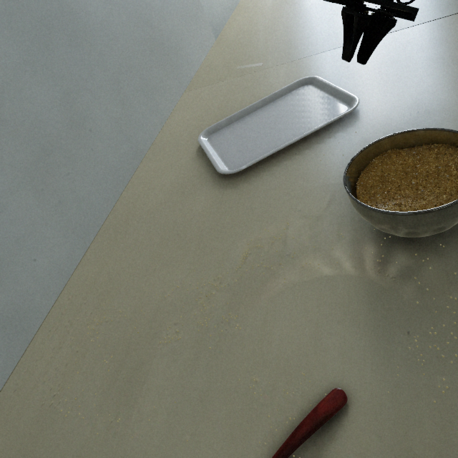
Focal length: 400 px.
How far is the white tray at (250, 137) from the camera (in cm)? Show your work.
Actual size ≈ 26.3 cm
Edges: (208, 157), (340, 87)
Size in pixels = √((340 - 208)² + (157 - 87)²) = 149 px
Distance = focal length × actual size / size in pixels = 400 × 26.3 / 149 = 70.6 cm
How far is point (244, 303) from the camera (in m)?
0.457
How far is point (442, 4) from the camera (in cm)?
82.0
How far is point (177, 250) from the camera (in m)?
0.572
